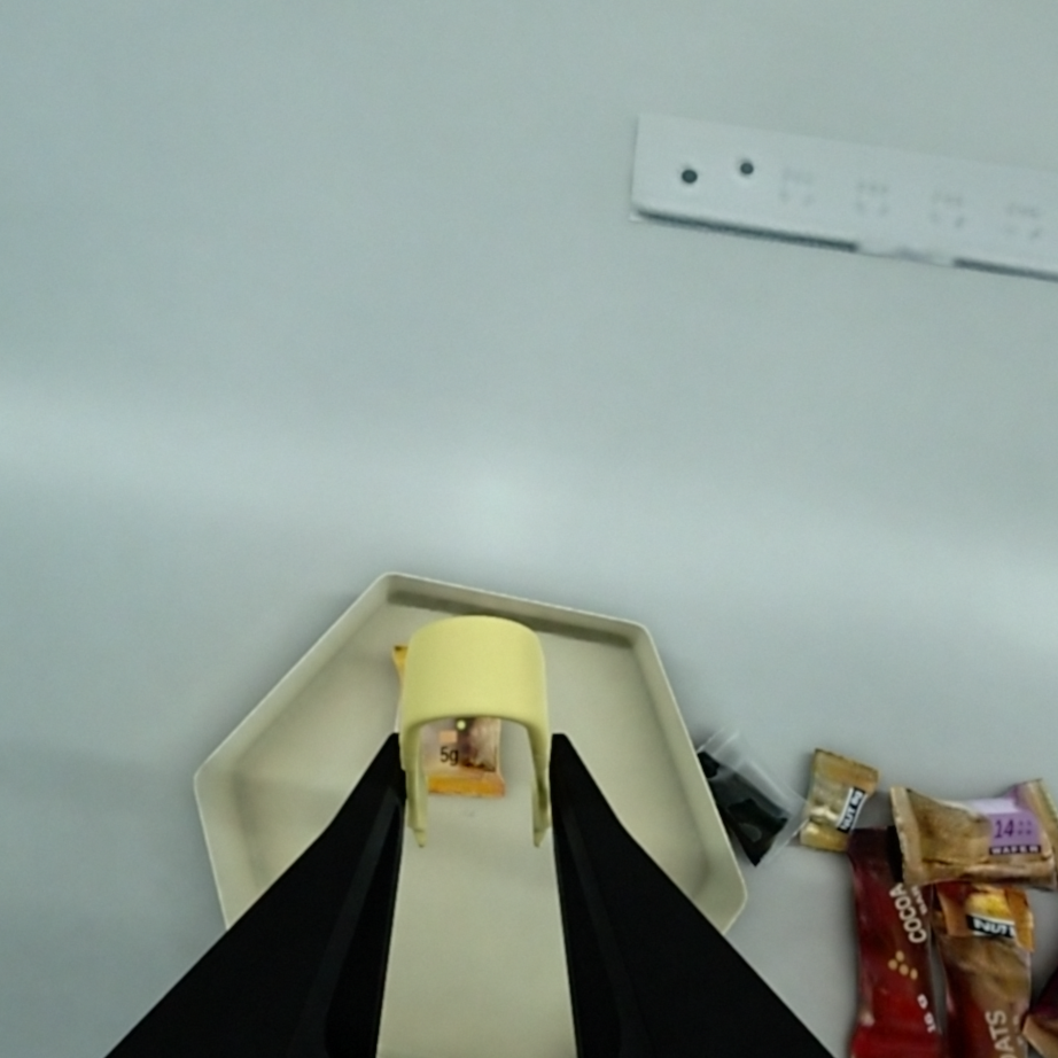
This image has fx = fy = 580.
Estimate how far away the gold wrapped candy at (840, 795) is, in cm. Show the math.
Actual size: about 4.0 cm
Opposite edges: (831, 850), (847, 759)
Size in pixels = sqrt((847 - 831)^2 + (850 - 759)^2) = 92 px
Depth = focal length * actual size / size in pixels = 580 * 4.0 / 92 = 25.2 cm
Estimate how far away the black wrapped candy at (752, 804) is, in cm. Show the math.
Actual size: about 5.5 cm
Opposite edges: (700, 747), (787, 842)
Size in pixels = sqrt((787 - 700)^2 + (842 - 747)^2) = 129 px
Depth = focal length * actual size / size in pixels = 580 * 5.5 / 129 = 24.7 cm
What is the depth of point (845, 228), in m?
0.332
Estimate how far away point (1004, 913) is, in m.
0.247
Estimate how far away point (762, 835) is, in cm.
25.6
